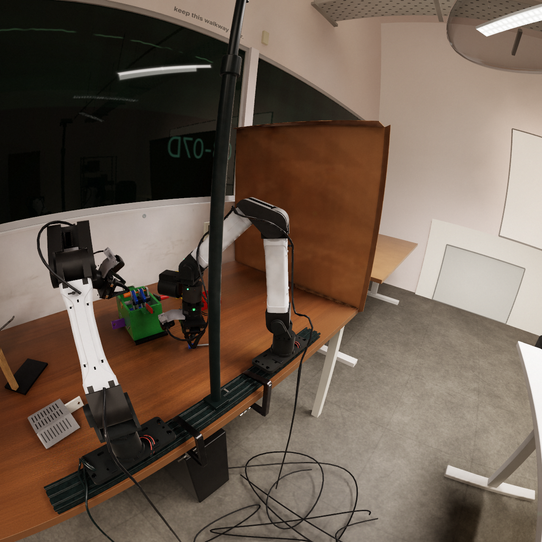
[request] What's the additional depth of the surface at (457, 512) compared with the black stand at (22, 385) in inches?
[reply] Just about 9.1 inches.
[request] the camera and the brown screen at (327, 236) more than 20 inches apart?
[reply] yes
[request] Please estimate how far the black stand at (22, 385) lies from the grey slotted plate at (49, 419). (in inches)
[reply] Around 7.9 inches.
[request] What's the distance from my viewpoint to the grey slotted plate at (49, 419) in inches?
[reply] 15.8 inches.
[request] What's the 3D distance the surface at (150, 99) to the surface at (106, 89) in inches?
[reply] About 8.5 inches.
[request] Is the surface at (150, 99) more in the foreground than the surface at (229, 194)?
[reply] yes
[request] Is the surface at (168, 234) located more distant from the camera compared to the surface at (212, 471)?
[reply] yes
